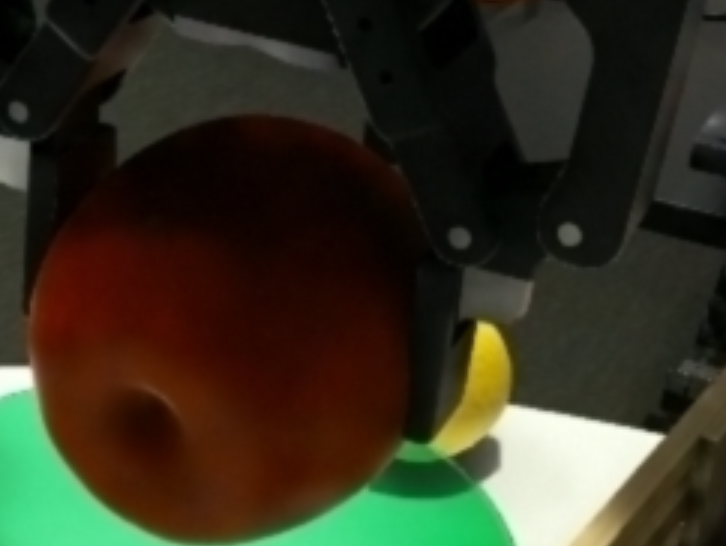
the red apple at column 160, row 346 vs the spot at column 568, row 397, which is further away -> Farther: the spot at column 568, row 397
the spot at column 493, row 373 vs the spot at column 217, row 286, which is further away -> Farther: the spot at column 493, row 373
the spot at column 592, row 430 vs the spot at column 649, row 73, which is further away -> Farther: the spot at column 592, row 430
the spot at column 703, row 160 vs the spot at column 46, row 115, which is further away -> Farther: the spot at column 703, row 160
